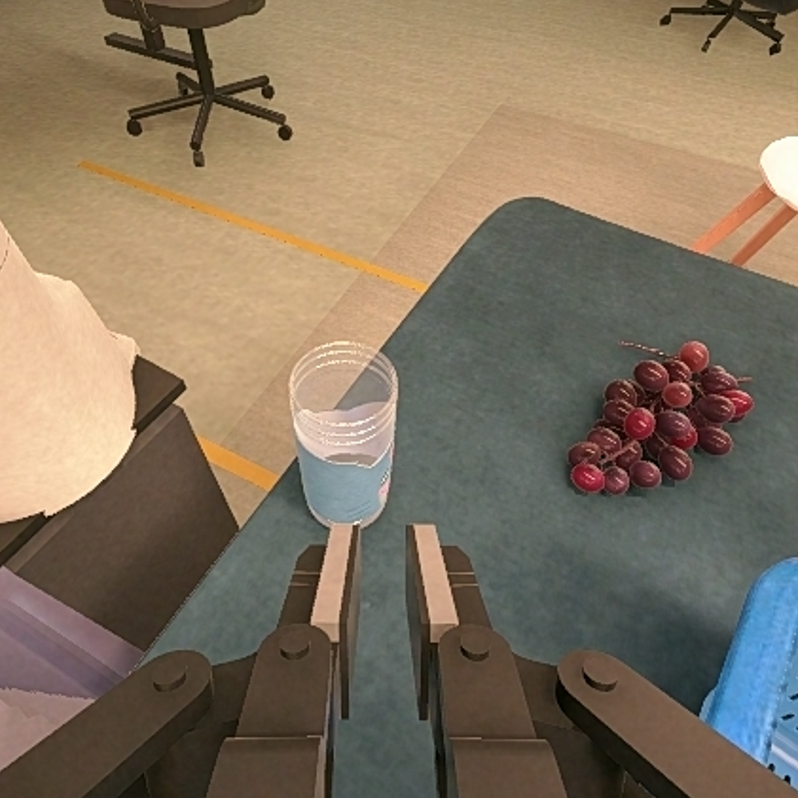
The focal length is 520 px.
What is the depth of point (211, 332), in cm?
143.8
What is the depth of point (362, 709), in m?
0.27
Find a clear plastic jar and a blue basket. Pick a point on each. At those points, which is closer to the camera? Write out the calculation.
Clear plastic jar: pixel (345, 397), depth ≈ 30.2 cm
Blue basket: pixel (770, 632), depth ≈ 19.6 cm
Compare the depths: 19.6 < 30.2
Closer: blue basket
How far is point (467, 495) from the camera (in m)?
0.34
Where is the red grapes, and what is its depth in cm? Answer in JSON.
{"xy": [645, 419], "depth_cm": 33.7}
